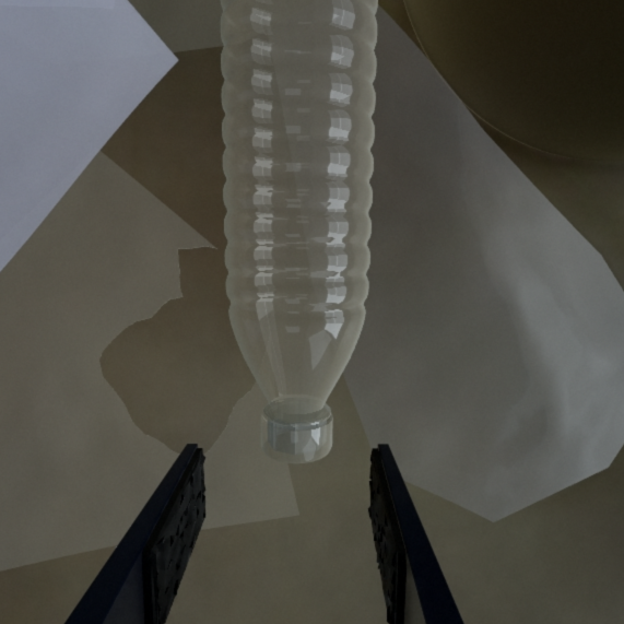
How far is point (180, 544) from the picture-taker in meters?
0.133

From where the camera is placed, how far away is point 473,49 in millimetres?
162

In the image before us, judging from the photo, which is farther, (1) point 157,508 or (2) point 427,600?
(1) point 157,508

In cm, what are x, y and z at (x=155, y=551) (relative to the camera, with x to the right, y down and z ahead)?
(-3.6, 5.6, 11.1)

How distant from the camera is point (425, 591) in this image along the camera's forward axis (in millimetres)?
96

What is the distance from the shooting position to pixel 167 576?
12.1 cm

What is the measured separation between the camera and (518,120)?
0.185m

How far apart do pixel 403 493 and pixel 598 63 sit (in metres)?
0.127

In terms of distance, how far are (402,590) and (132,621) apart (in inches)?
2.37

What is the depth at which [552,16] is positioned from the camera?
11.7 cm

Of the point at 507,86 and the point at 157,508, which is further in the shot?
the point at 507,86

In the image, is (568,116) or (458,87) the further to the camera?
(458,87)

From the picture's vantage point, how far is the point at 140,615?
0.109 meters

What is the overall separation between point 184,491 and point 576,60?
163mm

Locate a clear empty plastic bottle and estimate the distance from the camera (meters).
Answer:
(282, 230), 0.159 meters

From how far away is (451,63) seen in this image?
18.5 centimetres

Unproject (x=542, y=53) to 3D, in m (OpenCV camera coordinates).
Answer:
(0.067, -0.075, 0.133)

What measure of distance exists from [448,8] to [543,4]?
2.01 inches
